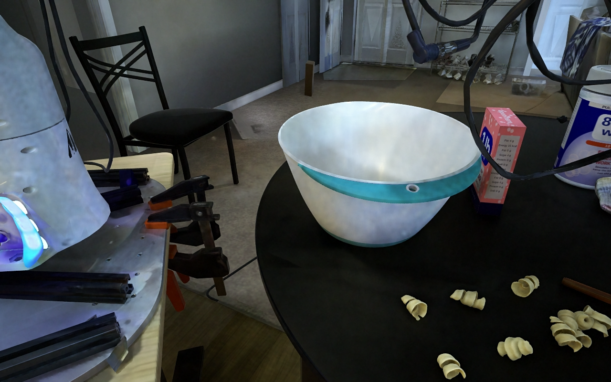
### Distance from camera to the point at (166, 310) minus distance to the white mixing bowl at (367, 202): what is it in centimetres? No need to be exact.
100 cm, approximately.

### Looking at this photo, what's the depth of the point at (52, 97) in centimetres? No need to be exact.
It's about 41 cm away.

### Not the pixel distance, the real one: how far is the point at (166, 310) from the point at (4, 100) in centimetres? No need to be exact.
approx 123 cm

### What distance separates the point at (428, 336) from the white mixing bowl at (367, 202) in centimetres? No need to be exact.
I'd say 17 cm.

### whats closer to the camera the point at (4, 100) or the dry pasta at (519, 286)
The point at (4, 100) is nearer the lens.

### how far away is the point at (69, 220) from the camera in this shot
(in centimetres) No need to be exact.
That's 44 cm.

